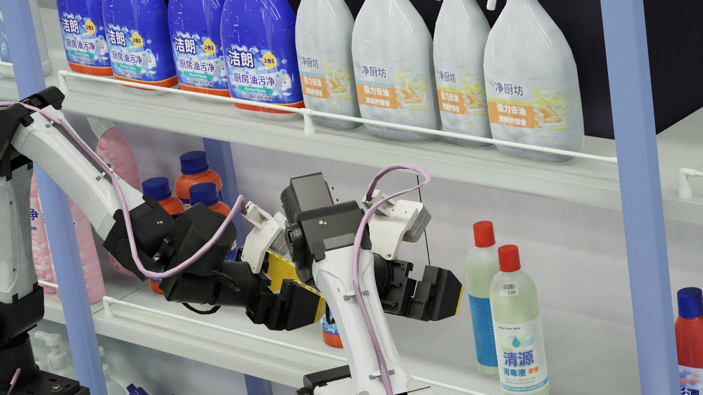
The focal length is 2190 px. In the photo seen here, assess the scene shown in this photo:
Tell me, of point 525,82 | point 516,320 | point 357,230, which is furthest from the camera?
point 516,320

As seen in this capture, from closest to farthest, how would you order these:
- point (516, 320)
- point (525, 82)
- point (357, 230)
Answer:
point (357, 230)
point (525, 82)
point (516, 320)

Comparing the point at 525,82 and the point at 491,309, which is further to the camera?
the point at 491,309

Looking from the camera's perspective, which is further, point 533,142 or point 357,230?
point 533,142

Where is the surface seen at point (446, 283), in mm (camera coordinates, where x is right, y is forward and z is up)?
(108, 2478, -97)

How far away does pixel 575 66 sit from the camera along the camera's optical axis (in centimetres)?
248.7

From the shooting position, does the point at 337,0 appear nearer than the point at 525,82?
No

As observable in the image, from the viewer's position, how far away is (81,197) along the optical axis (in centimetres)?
273.2

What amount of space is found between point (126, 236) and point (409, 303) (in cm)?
41.6

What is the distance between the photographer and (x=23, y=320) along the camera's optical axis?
292.3 cm

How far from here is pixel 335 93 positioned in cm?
270.5

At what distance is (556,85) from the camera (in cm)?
247.5

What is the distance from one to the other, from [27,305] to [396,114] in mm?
609

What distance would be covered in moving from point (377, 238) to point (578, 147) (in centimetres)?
25.4

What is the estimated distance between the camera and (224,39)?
2.806 metres

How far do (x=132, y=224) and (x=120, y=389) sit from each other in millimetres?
808

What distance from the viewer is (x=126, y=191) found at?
8.948 ft

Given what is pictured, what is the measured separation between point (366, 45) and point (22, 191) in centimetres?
51.9

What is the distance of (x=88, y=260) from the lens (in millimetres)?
3194

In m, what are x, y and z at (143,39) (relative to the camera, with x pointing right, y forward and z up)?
(-0.278, 2.930, 0.211)

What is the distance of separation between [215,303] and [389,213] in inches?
12.41

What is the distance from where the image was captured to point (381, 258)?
2483mm

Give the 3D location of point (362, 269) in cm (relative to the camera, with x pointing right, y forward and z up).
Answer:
(1.2, 232.5, -7.6)
